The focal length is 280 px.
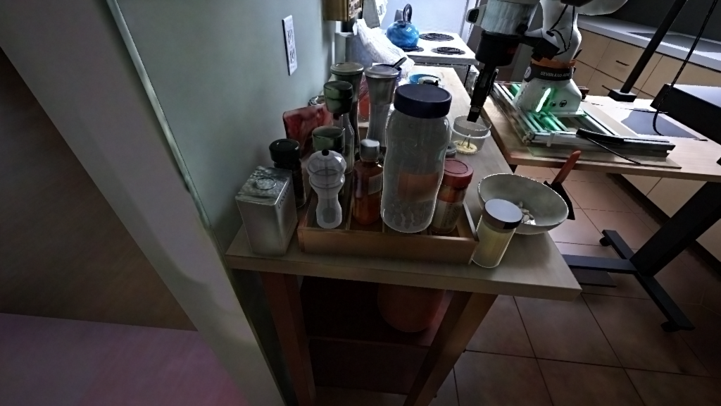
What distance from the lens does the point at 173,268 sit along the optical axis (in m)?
0.441

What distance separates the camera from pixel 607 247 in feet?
5.614

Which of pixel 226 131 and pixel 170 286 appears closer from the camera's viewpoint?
pixel 226 131

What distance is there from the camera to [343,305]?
0.810m

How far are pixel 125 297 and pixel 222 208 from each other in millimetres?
1378

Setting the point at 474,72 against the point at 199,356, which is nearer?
the point at 199,356

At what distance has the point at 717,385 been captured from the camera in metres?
1.141

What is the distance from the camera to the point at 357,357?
104.5 centimetres

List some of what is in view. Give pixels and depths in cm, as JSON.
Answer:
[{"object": "white bowl", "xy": [514, 189], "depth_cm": 54.6}, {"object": "garlic jar", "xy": [503, 223], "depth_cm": 37.2}, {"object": "rectangular tin", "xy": [260, 207], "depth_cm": 36.9}]

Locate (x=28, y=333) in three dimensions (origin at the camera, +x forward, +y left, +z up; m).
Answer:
(1.204, 1.414, -0.553)

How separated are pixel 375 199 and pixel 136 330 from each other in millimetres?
1381

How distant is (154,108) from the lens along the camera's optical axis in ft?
0.897

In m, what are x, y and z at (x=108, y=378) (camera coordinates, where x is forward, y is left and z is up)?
(1.084, 0.966, -0.674)

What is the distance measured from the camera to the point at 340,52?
1162 millimetres

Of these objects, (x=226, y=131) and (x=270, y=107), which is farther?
(x=270, y=107)

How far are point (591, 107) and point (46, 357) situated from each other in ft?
7.811

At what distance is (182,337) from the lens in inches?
47.68

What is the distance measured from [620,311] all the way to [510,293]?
1.468 m
